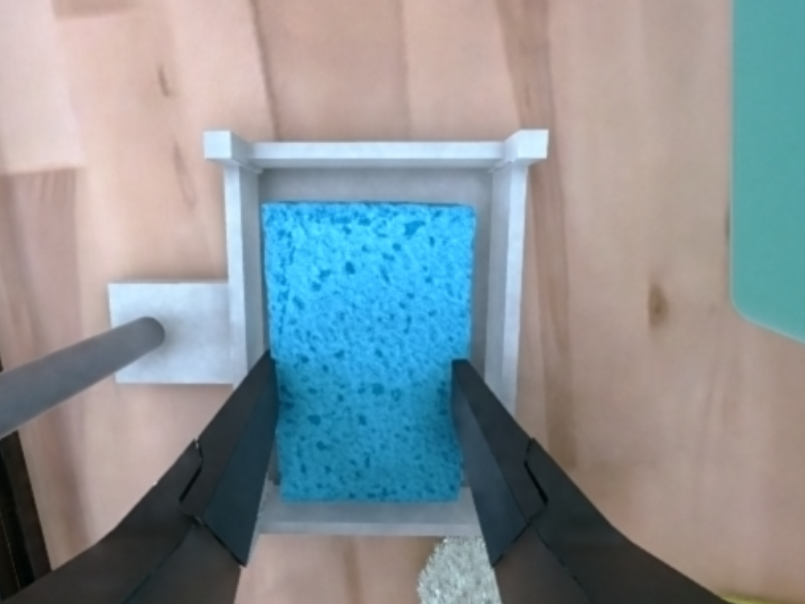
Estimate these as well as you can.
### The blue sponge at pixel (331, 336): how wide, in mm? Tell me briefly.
Somewhere near 62 mm.

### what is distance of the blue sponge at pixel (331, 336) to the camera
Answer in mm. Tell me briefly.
Close to 105 mm.

